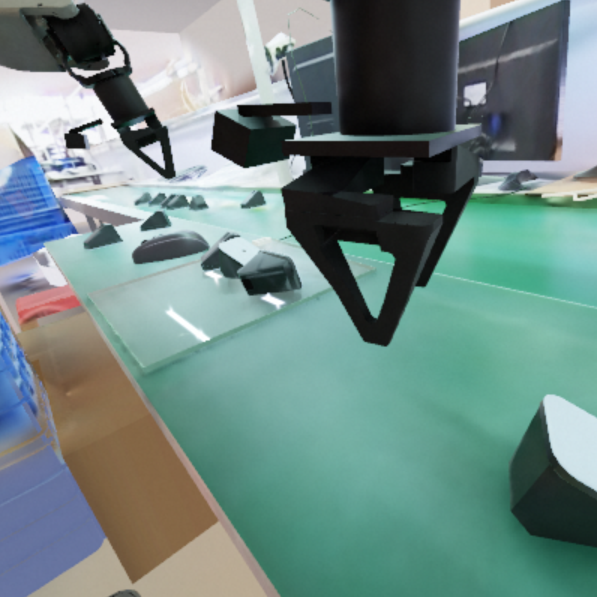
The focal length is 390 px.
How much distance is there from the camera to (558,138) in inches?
25.22

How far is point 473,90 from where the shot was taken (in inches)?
32.40

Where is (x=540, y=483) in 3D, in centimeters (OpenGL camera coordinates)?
(9.5, -7.0, -13.3)

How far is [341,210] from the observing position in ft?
0.51

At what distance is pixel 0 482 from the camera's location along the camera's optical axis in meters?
1.07

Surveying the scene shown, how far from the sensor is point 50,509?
1137 millimetres

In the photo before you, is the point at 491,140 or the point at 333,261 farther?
the point at 491,140

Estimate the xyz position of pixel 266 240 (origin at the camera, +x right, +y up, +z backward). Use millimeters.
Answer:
(-35, 104, -693)

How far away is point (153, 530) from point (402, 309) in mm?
1141

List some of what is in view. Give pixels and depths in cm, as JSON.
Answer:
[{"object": "charging dock", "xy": [284, 275], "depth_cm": 43.7}, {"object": "dark grey computer mouse", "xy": [194, 245], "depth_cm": 73.5}, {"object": "clear glass plate", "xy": [221, 309], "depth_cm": 44.7}]

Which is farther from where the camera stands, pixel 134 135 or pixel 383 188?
pixel 134 135

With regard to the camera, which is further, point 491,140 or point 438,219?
point 491,140

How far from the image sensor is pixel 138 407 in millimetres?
1054

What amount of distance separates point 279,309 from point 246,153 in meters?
0.22

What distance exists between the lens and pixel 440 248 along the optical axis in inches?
9.08

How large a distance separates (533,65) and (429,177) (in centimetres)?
74.2

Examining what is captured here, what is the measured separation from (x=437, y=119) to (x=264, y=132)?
0.10 metres

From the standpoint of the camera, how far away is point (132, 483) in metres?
1.03
